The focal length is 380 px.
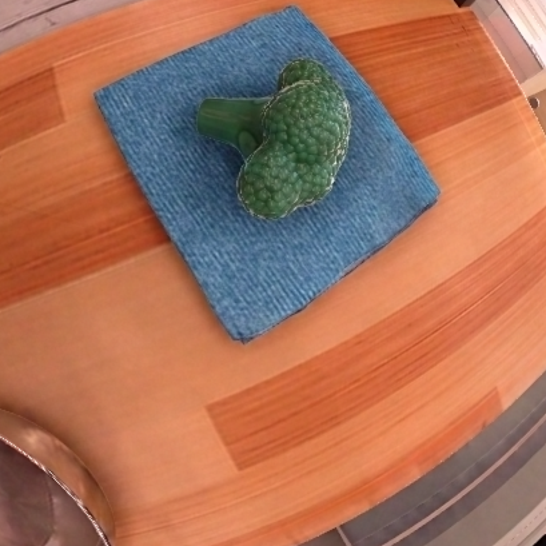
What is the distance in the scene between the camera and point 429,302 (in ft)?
0.49

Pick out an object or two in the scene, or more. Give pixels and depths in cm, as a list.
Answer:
- green vegetable (311, 136): 10.1 cm

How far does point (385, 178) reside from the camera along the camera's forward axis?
14.0 centimetres

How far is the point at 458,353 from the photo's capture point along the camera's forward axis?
152 mm

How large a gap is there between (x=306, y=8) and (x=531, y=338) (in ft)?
0.64

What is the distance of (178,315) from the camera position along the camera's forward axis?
131mm

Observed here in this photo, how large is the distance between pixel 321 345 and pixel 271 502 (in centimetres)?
6.8

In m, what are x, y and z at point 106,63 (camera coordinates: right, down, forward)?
(-0.068, -0.083, 0.127)

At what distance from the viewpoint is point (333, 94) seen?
104mm

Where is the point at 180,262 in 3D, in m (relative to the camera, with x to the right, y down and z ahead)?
(-0.032, -0.003, 0.132)

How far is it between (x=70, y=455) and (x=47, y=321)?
5.0 cm

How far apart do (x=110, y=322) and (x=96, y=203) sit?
4.3 cm

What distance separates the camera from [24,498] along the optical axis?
0.12m

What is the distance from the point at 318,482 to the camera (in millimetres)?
139

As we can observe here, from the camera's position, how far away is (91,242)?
0.13 m
